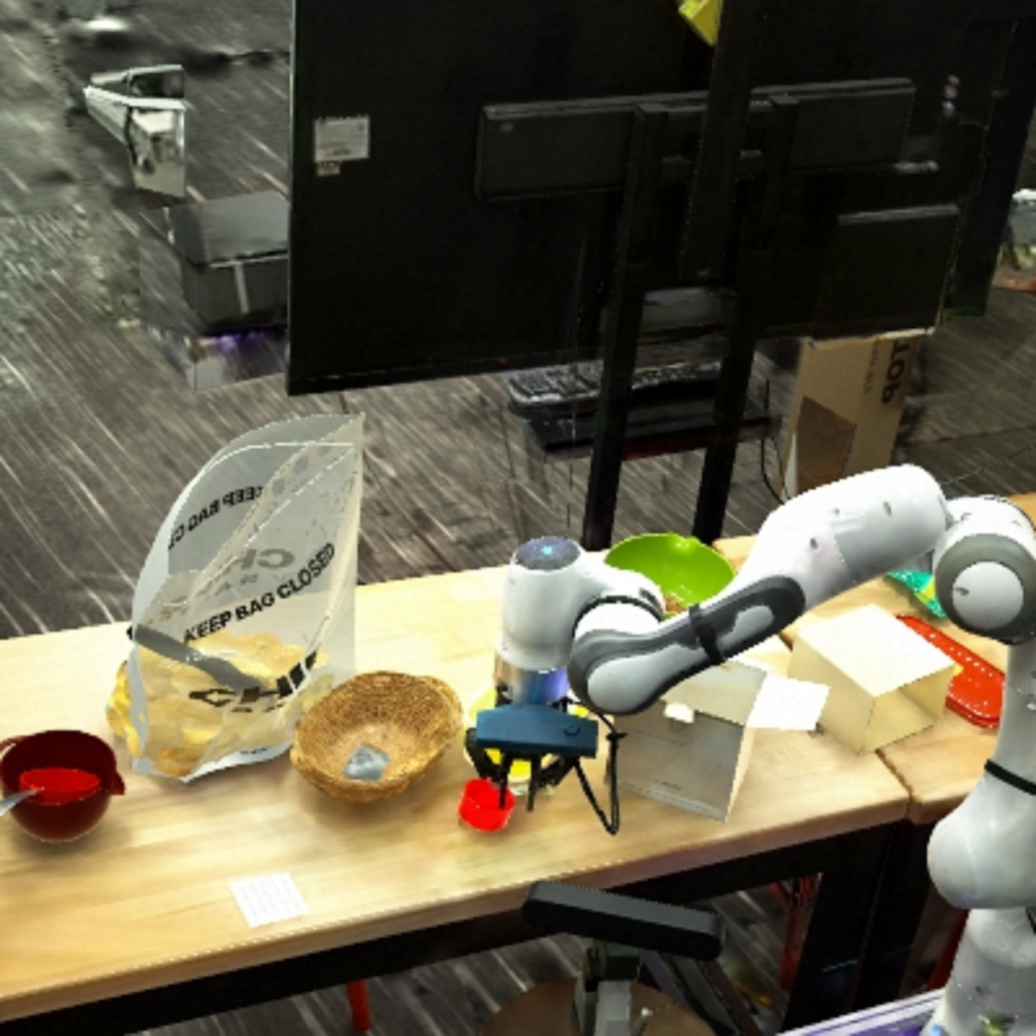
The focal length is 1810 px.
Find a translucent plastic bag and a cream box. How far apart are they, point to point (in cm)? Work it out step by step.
Translucent plastic bag: at (213, 604), depth ≈ 199.5 cm
Cream box: at (858, 646), depth ≈ 233.1 cm
Difference in the image plane ≈ 77.0 cm
Depth difference = 233.1 - 199.5 = 33.6 cm
Straight-line distance = sqrt(difference in the image plane^2 + depth difference^2) = sqrt(77.0^2 + 33.6^2) = 84.0 cm
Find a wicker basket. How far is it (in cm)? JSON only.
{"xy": [394, 739], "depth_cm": 219.4}
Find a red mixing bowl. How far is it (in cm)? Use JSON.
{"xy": [66, 744], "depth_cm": 206.3}
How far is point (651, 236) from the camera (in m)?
3.25
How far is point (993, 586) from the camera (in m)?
1.76
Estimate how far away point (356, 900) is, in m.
2.00
